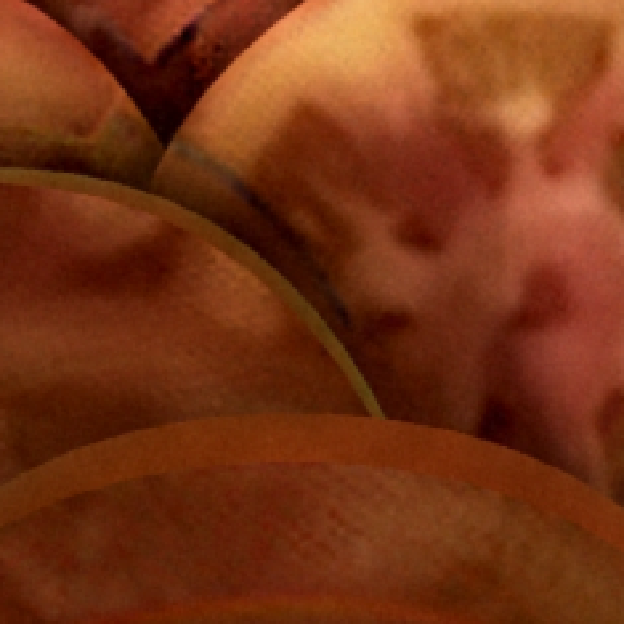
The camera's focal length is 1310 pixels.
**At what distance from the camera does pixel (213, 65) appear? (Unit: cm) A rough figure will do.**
Pixel (213, 65) sits about 14 cm away.

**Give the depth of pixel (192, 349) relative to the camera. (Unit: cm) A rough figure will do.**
The camera is 11 cm from pixel (192, 349).

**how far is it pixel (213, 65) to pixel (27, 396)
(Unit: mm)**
My estimate is 41 mm.

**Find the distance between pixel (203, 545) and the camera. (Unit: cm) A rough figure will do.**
Pixel (203, 545) sits about 9 cm away.

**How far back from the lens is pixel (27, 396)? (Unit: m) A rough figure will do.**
Pixel (27, 396) sits about 0.12 m away.

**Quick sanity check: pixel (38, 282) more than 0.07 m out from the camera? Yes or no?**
yes

